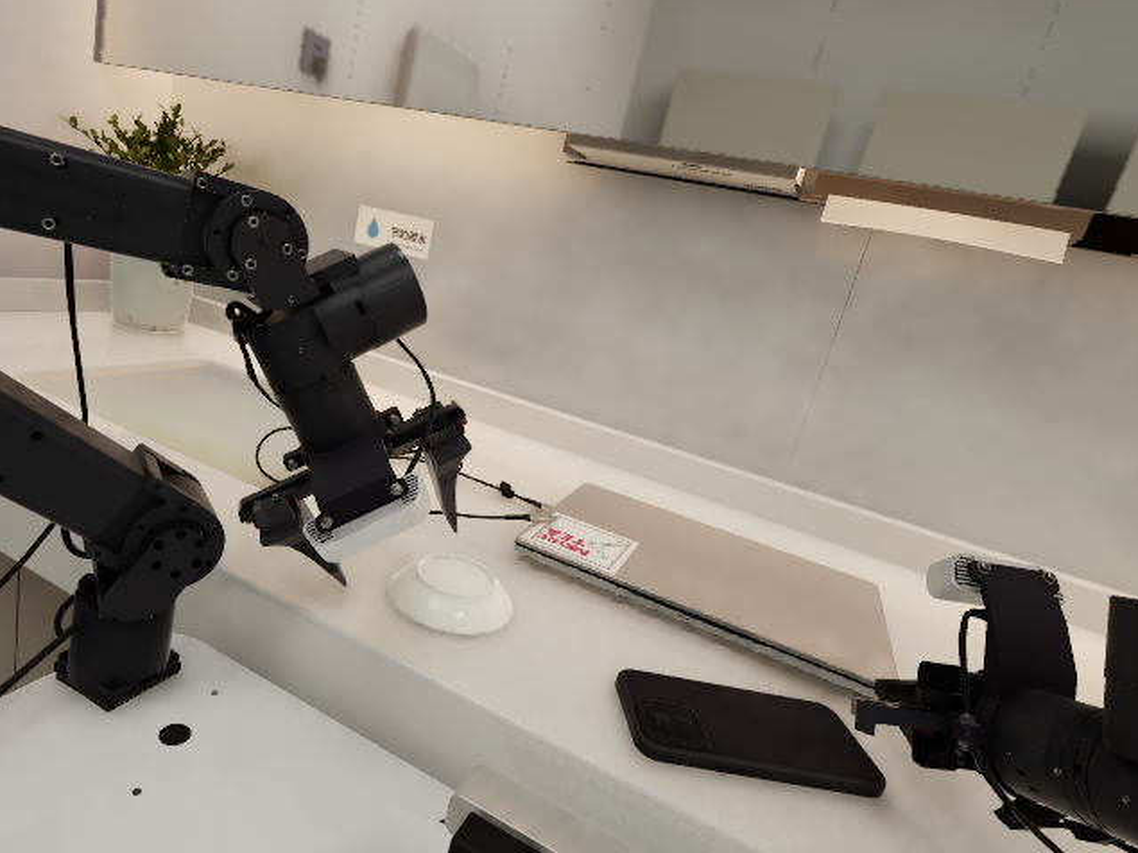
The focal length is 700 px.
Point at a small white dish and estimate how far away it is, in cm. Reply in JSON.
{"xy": [427, 603], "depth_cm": 51.6}
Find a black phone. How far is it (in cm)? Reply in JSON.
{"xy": [732, 730], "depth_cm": 45.2}
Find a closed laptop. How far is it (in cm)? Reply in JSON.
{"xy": [606, 533], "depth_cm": 69.4}
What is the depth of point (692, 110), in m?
0.752
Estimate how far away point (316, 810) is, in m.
0.400
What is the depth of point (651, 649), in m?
0.547
